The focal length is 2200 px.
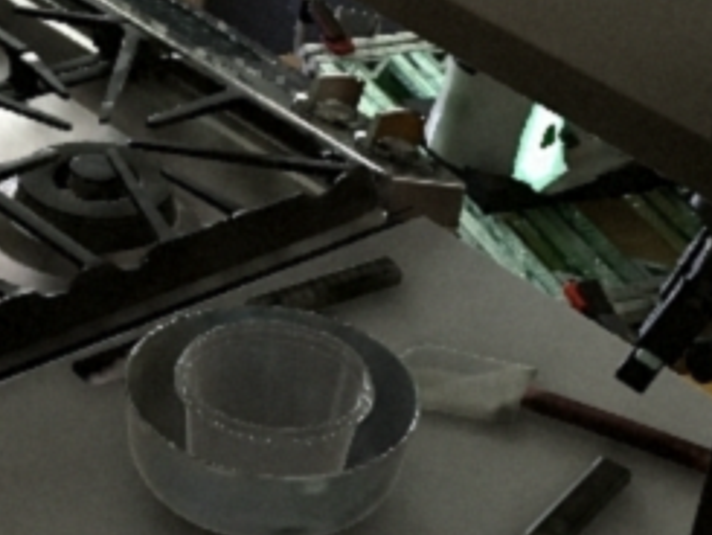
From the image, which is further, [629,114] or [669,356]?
[669,356]

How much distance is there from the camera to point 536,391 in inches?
56.58

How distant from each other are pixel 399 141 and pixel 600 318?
23.6 centimetres

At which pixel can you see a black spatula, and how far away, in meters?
[600, 489], 1.352 meters

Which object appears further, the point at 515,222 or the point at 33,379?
the point at 515,222

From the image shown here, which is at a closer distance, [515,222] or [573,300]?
[573,300]

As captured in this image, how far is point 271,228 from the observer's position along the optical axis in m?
1.533

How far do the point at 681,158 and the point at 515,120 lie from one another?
1.351 m

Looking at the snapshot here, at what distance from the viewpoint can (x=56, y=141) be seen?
1722mm

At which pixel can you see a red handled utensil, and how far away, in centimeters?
(510,382), 144.3 centimeters

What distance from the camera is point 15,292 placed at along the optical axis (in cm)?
139.8

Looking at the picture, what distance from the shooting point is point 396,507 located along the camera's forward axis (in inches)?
52.61

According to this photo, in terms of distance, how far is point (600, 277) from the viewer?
188.1cm

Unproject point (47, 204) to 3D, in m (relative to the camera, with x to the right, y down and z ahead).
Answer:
(-0.218, -0.044, 1.569)

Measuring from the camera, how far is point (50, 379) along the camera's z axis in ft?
4.613

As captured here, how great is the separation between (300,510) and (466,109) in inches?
30.13

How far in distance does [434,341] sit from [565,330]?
0.323 ft

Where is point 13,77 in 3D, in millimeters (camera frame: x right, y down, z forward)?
(-261, -145, 1697)

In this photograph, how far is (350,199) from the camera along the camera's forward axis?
1583mm
